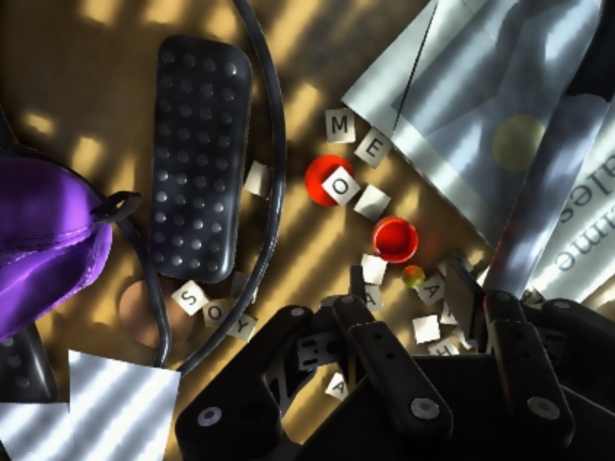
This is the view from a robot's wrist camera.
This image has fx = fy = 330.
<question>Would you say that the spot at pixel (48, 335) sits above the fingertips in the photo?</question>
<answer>No.</answer>
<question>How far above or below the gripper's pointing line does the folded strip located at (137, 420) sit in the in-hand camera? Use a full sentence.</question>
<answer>Seen from the wrist camera, the folded strip located at (137, 420) sits off the gripper axis vertically, at 13.6 cm down.</answer>
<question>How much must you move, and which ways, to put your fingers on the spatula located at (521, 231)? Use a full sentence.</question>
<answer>To touch the spatula located at (521, 231), the robot must shift its gripper 7.2 cm to the right, 1.7 cm up and 2.9 cm forward.</answer>
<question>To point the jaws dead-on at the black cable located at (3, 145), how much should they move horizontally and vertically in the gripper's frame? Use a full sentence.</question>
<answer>The in-plane displacement between the gripper axis and the black cable located at (3, 145) amounts to 24.8 cm to the left and 6.2 cm up.</answer>
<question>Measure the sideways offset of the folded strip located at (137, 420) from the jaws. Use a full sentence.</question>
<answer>Relative to the jaws, the side-to-side position of the folded strip located at (137, 420) is 18.8 cm to the left.</answer>
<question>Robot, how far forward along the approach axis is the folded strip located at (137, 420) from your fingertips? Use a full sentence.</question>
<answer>Projected onto the approach axis, the distance from the fingertips to the folded strip located at (137, 420) comes to 3.1 cm.</answer>
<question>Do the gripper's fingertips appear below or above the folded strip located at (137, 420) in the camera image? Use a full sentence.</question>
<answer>The gripper's fingertips appear above the folded strip located at (137, 420) in the camera image.</answer>
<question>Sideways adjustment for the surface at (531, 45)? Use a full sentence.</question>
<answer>The lateral shift required before the jaws line up with the surface at (531, 45) is 7.4 cm to the right.</answer>
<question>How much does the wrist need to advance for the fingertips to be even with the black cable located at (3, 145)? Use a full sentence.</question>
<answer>Projected onto the approach axis, the distance from the fingertips to the black cable located at (3, 145) comes to 6.6 cm.</answer>
